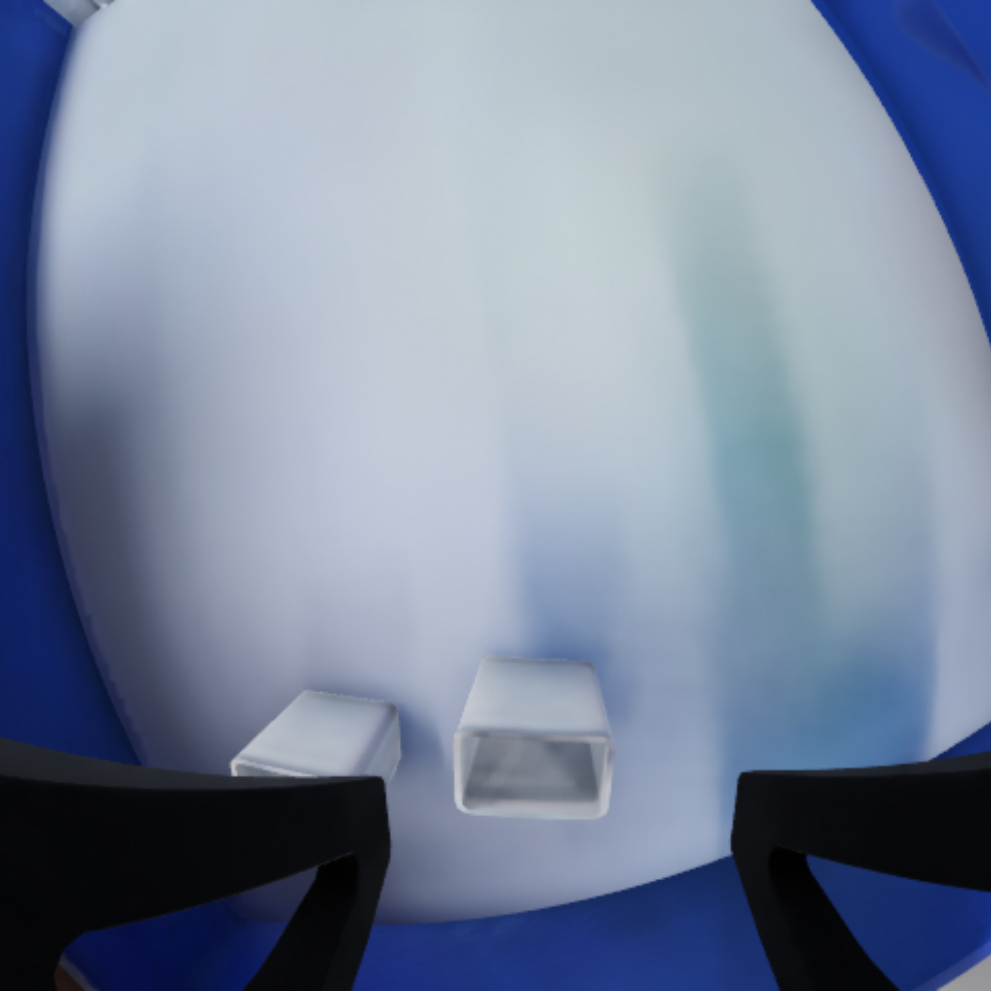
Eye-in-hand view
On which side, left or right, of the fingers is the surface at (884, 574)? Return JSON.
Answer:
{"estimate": "right"}
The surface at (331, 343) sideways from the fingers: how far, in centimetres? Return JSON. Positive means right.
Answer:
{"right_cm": -6.5}
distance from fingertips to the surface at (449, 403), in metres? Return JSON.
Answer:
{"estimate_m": 0.109}
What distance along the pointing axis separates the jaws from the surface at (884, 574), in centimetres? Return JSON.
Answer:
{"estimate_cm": 7.4}
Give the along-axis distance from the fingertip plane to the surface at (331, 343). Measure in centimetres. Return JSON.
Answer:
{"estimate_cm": 6.3}
